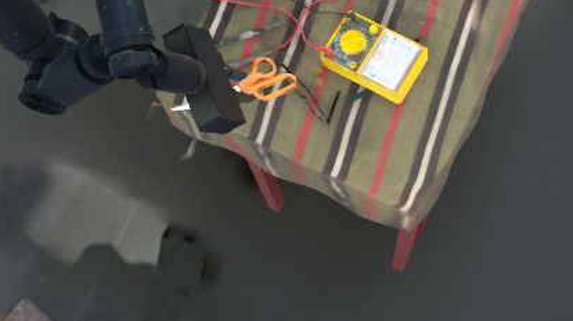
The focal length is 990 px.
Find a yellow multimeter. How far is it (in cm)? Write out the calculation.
Location: (370, 49)
Endpoints: (332, 35), (416, 78)
Size in the image = √((416 − 332)² + (78 − 35)²) = 94 px
True size ≈ 16.1 cm
Distance = focal length × true size ÷ size in the image = 990 × 16.1 ÷ 94 = 169.6 cm
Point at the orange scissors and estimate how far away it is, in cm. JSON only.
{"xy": [252, 82], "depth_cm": 162.0}
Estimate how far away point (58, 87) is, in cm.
142.7
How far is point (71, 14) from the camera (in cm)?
211.5
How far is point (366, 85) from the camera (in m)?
1.66
